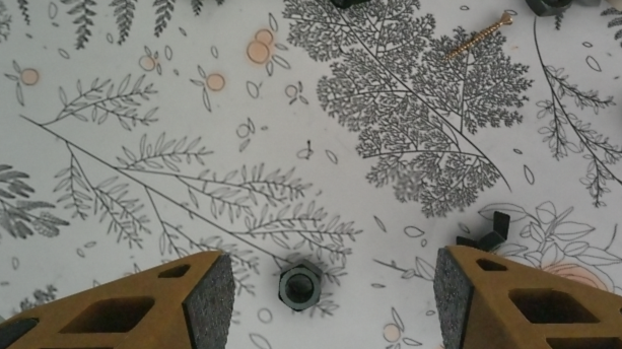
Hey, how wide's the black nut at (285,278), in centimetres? around 1.8 centimetres
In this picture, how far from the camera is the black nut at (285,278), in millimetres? around 168 millimetres
